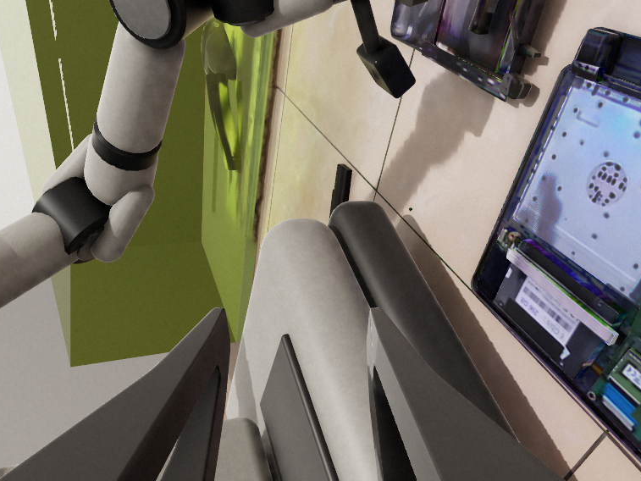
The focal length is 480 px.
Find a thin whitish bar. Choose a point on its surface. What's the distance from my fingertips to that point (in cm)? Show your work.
Where the fingertips would meet: pixel (298, 324), depth ≈ 12.7 cm
Thin whitish bar: pixel (567, 301), depth ≈ 36.0 cm
Ahead = object depth − fingertip depth = 36.0 − 12.7 = 23.3 cm
Right of the fingertips ≈ 19.6 cm
Down from the fingertips ≈ 0.2 cm
Total distance = √(ahead² + right² + down²) = √(23.3² + 19.6² + 0.2²) = 30.4 cm
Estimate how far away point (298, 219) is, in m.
0.512
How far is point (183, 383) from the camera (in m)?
0.087
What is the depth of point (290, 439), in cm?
45.8
